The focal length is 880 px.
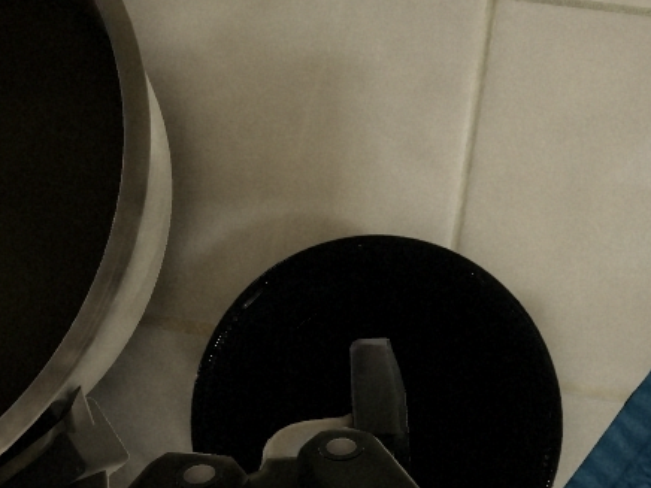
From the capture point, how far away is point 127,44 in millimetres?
203

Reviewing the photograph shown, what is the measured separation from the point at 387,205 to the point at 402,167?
0.01m

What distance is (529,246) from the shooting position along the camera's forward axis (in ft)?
0.81

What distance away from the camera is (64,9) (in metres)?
0.27

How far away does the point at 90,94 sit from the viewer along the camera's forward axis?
10.35 inches

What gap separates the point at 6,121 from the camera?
0.867 ft

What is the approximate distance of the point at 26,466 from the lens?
19.9cm

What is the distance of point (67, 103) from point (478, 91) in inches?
4.73

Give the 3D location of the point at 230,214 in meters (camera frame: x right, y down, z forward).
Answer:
(-0.027, -0.009, 0.257)

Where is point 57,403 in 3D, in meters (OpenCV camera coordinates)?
(-0.061, 0.037, 0.207)

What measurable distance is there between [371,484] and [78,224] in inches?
6.70

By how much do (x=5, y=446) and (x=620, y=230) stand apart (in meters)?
0.17

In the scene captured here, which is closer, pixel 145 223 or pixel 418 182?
pixel 145 223

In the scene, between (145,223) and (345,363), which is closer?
(145,223)

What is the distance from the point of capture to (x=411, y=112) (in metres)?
0.26

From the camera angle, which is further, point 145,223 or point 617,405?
point 617,405

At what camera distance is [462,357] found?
0.789 ft

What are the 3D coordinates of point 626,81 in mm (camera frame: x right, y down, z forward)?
(87, -47, 250)

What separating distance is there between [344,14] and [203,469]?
0.587 feet

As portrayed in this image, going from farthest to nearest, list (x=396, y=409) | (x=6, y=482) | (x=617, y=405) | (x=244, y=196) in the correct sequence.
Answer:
(x=244, y=196) → (x=617, y=405) → (x=6, y=482) → (x=396, y=409)

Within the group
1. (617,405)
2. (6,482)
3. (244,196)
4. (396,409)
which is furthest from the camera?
(244,196)

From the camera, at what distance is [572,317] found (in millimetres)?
241

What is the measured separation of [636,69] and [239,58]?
116 millimetres
